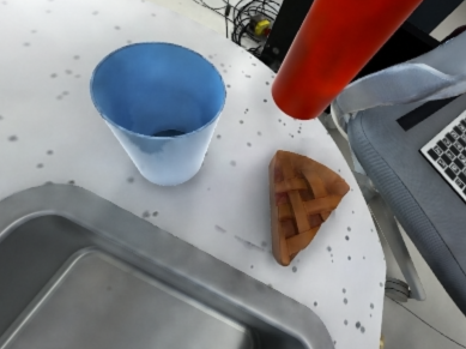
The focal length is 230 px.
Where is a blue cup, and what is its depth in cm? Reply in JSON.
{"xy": [133, 96], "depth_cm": 11.0}
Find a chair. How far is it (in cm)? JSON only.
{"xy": [369, 125], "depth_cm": 40.8}
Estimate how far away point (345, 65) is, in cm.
9.8
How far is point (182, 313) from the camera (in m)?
0.162
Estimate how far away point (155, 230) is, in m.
0.121
